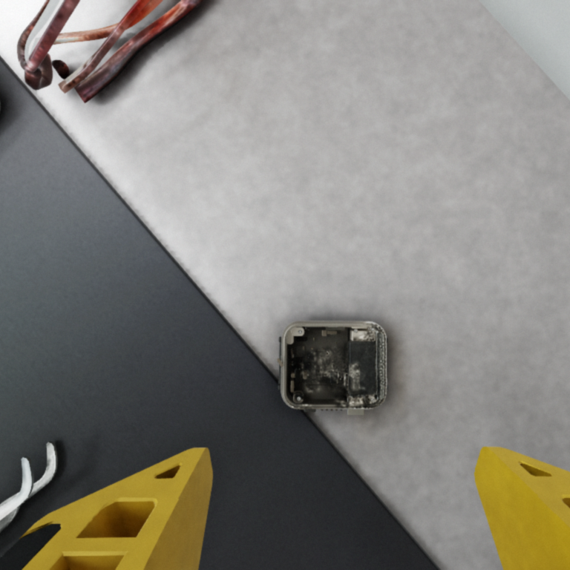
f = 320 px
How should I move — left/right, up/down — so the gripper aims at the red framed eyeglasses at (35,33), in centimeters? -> 11.7 cm to the left and 12.0 cm up.
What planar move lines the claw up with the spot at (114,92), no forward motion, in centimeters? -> 9.8 cm to the left and 10.2 cm up.
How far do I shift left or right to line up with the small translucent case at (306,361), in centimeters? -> 1.1 cm to the left.
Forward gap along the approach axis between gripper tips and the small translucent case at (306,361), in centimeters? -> Around 4.8 cm.
